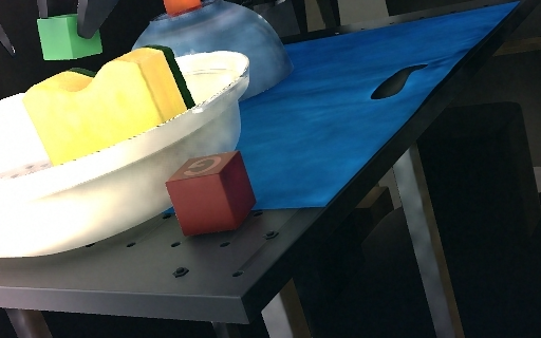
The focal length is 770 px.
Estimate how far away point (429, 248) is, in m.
0.70
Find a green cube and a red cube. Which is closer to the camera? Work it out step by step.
Green cube: at (70, 45), depth ~ 53.0 cm
Red cube: at (230, 198), depth ~ 36.1 cm
Depths: 36.1 < 53.0
Closer to the camera: red cube
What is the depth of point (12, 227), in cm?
38.0
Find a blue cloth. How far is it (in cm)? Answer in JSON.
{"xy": [313, 151], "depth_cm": 43.8}
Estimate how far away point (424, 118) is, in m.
0.46
